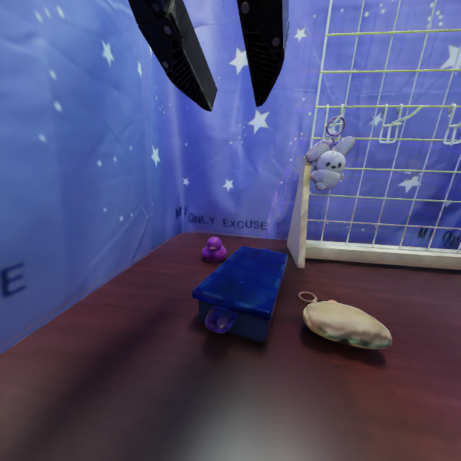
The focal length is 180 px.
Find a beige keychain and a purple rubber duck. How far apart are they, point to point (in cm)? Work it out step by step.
Beige keychain: pixel (328, 317), depth ≈ 16.4 cm
Purple rubber duck: pixel (215, 252), depth ≈ 33.4 cm
Gap in the image plane ≈ 12.1 cm
Depth gap = 33.4 − 16.4 = 17.0 cm
Distance = √(gap in the image plane² + depth gap²) = √(12.1² + 17.0²) = 20.9 cm
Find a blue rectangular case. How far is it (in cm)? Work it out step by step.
Position in the image: (222, 297)
Edge pixels: (203, 280), (277, 300)
Span in the image = √((277 − 203)² + (300 − 280)²) = 77 px
Real span ≈ 7.9 cm
Depth = focal length × real span / span in the image = 180 × 7.9 / 77 = 18.5 cm
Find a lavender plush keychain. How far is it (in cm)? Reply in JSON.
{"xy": [327, 176], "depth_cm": 31.3}
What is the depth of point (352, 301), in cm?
24.2
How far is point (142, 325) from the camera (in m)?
0.187
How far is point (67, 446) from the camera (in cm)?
10.2
